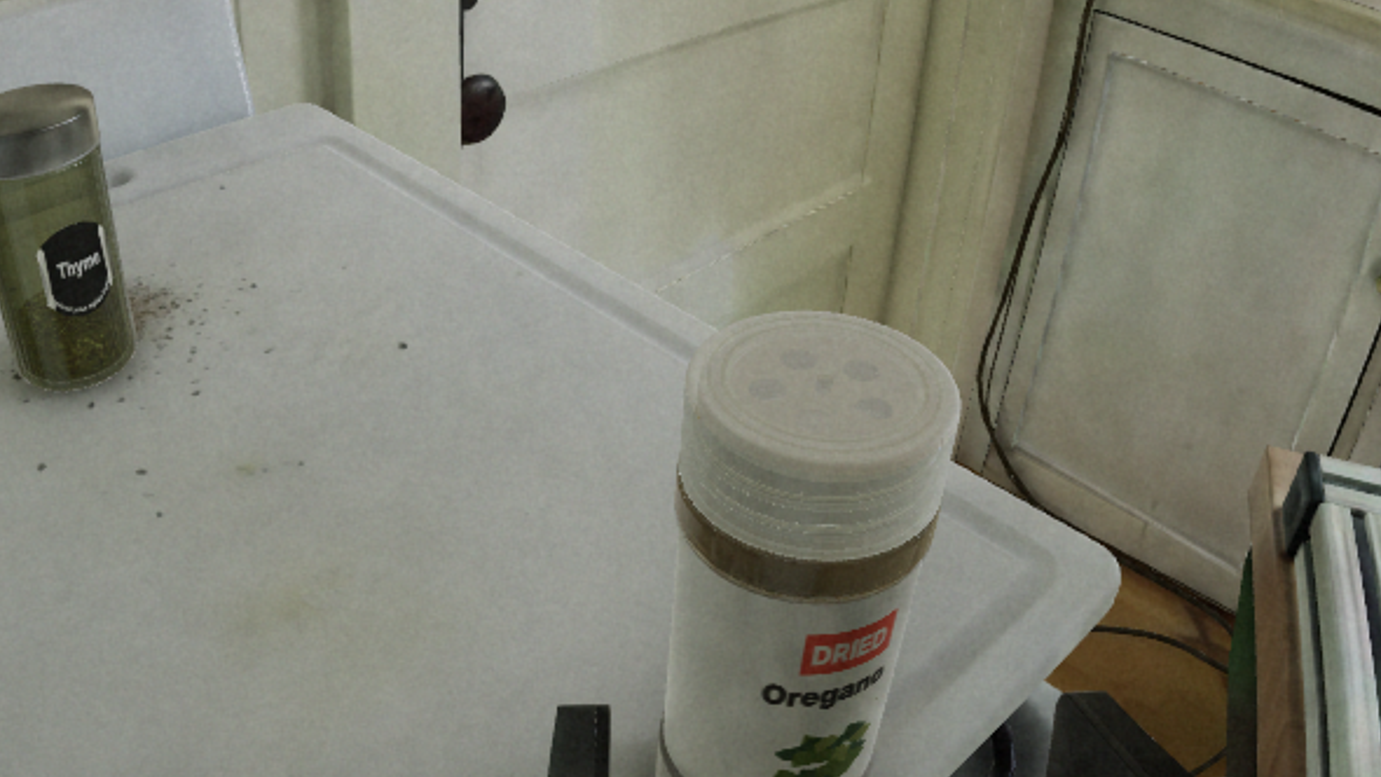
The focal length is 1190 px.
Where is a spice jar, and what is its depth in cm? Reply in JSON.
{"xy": [799, 670], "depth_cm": 18.8}
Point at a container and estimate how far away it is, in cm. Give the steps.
Location: (834, 438)
Endpoints: (681, 423), (952, 447)
Apparent size = √((952 − 681)² + (447 − 423)²) = 272 px
Physical size ≈ 4.1 cm
Depth = focal length × physical size ÷ apparent size = 1190 × 4.1 ÷ 272 = 17.9 cm
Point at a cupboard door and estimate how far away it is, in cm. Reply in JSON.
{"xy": [1227, 239], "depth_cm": 140.3}
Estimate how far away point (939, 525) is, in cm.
31.6
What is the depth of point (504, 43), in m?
0.976
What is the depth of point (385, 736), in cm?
24.9
